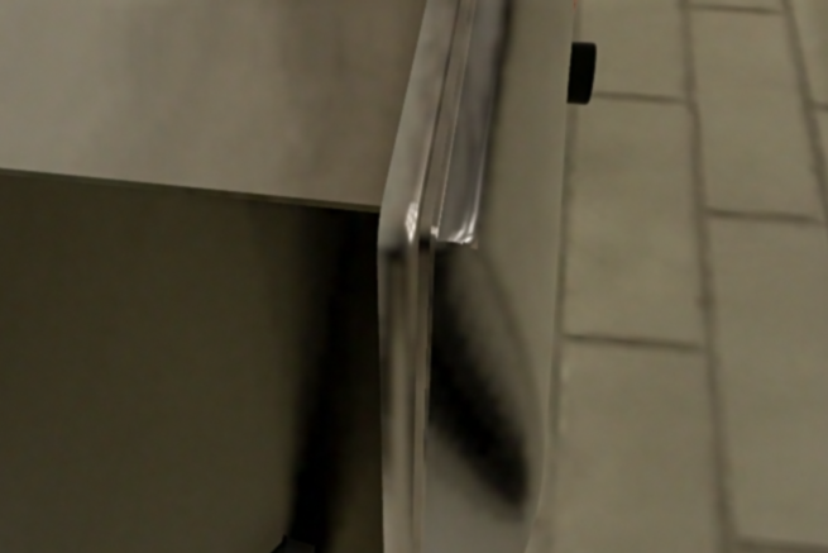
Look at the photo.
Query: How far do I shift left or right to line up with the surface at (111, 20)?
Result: My estimate is 0.043 meters left.
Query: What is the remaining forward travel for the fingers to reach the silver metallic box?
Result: Around 0.028 meters forward.
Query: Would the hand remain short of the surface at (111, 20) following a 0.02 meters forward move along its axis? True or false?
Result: true
